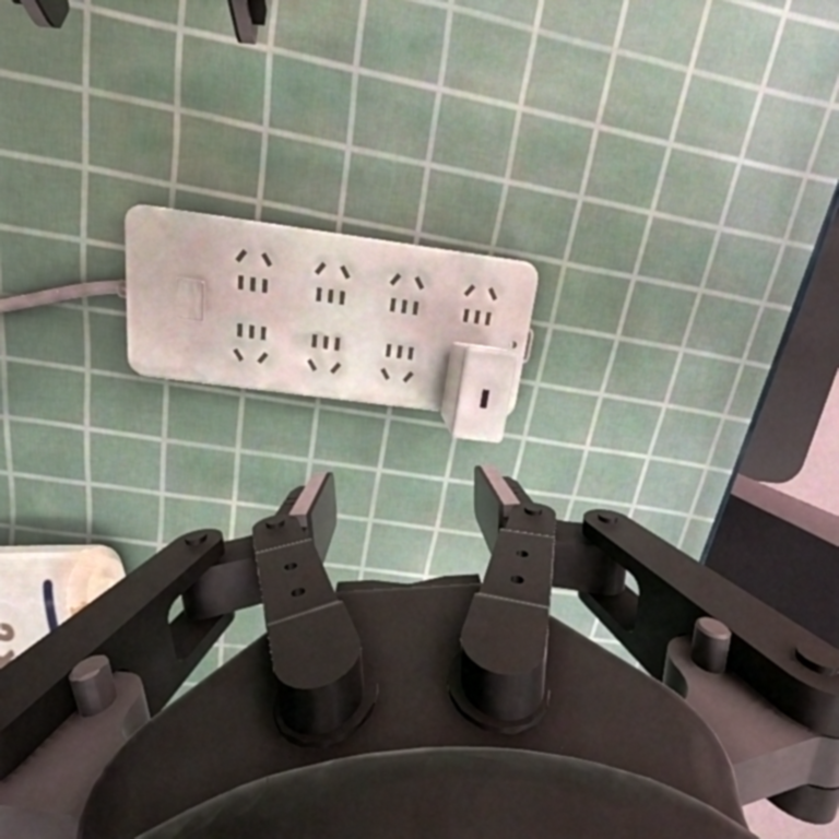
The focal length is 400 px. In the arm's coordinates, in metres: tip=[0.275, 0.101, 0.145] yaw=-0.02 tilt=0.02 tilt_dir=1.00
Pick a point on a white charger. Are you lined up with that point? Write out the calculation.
White charger: pixel (485, 410)
Where the gripper would land: (401, 422)
Error right in the picture: about 0.041 m
Error up in the picture: about 0.024 m
Picture right, in the arm's axes = (cos(yaw), sin(yaw)) = (cos(-0.02), sin(-0.02)) = (1.000, -0.020)
Picture up, in the arm's axes = (-sin(yaw), cos(yaw)) = (0.020, 1.000)
Move = error right * picture right + error up * picture up = 0.041 * (1.000, -0.020) + 0.024 * (0.020, 1.000) = (0.041, 0.023) m
Goal = tip + move = (0.275, 0.101) + (0.041, 0.023) = (0.316, 0.124) m
Length of the move = sqrt(0.041^2 + 0.023^2) = 0.047 m
Lined up (within 0.02 m)? 0.047 >= 0.02, so no
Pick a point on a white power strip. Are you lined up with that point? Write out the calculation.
White power strip: pixel (223, 320)
Where the gripper would land: (401, 422)
Error right in the picture: about -0.095 m
Error up in the picture: about 0.069 m
Picture right, in the arm's axes = (cos(yaw), sin(yaw)) = (cos(-0.02), sin(-0.02)) = (1.000, -0.020)
Picture up, in the arm's axes = (-sin(yaw), cos(yaw)) = (0.020, 1.000)
Move = error right * picture right + error up * picture up = -0.095 * (1.000, -0.020) + 0.069 * (0.020, 1.000) = (-0.094, 0.071) m
Goal = tip + move = (0.275, 0.101) + (-0.094, 0.071) = (0.181, 0.172) m
Length of the move = sqrt((-0.094)^2 + 0.071^2) = 0.118 m
Lined up (within 0.02 m)? 0.118 >= 0.02, so no
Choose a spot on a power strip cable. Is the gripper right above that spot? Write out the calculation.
Power strip cable: pixel (109, 285)
Where the gripper would land: (401, 422)
Error right in the picture: about -0.162 m
Error up in the picture: about 0.090 m
Picture right, in the arm's axes = (cos(yaw), sin(yaw)) = (cos(-0.02), sin(-0.02)) = (1.000, -0.020)
Picture up, in the arm's axes = (-sin(yaw), cos(yaw)) = (0.020, 1.000)
Move = error right * picture right + error up * picture up = -0.162 * (1.000, -0.020) + 0.090 * (0.020, 1.000) = (-0.160, 0.093) m
Goal = tip + move = (0.275, 0.101) + (-0.160, 0.093) = (0.115, 0.194) m
Length of the move = sqrt((-0.160)^2 + 0.093^2) = 0.185 m
Lined up (within 0.02 m)? 0.185 >= 0.02, so no
